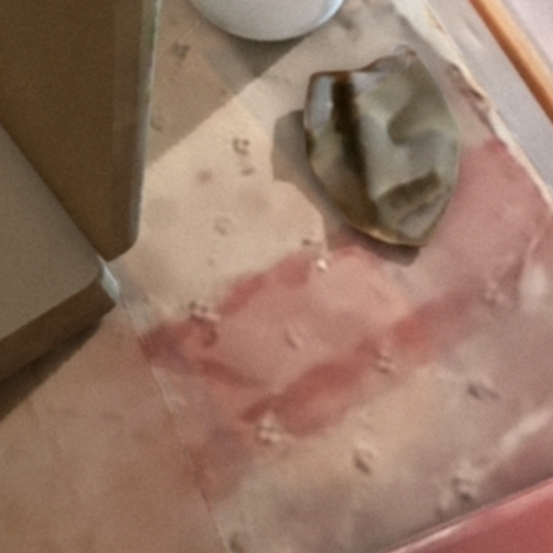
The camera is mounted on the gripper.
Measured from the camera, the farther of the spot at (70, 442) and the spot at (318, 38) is the spot at (318, 38).
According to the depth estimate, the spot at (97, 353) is 31.0 centimeters from the camera.
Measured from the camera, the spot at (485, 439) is 31.7 centimeters away.
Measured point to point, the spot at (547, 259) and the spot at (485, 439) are 11.0 centimeters apart.
